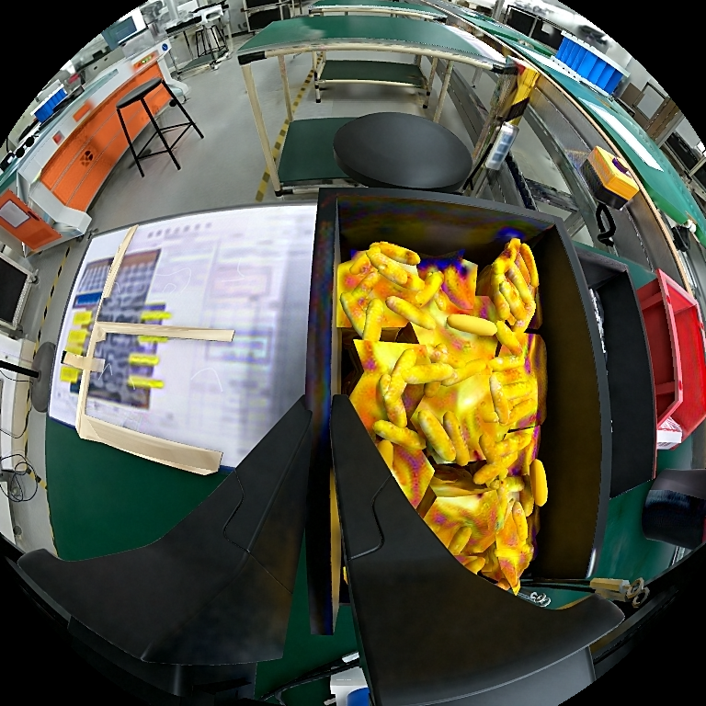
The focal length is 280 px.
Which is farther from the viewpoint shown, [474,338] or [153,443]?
[153,443]

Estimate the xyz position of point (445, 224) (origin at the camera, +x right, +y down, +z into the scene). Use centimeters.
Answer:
(3.8, -5.2, 10.2)

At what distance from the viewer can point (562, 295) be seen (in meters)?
0.09

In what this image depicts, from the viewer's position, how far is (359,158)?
0.50m

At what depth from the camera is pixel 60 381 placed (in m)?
0.17

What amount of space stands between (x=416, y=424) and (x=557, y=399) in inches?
2.54

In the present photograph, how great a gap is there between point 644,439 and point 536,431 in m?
0.12

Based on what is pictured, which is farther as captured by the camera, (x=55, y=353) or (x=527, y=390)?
(x=55, y=353)

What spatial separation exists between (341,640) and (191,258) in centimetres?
33.1

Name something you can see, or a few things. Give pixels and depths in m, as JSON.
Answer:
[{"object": "work instruction sheet", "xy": [256, 387], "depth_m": 0.178}]

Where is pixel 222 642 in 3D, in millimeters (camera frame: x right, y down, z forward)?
(-17, 38, 20)

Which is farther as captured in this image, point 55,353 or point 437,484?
point 55,353

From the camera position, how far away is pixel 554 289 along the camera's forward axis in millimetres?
97

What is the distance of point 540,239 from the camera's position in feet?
0.33

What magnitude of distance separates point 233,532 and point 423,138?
754mm

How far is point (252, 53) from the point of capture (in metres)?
0.41

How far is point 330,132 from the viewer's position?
1.06 m

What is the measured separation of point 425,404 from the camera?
0.308 feet
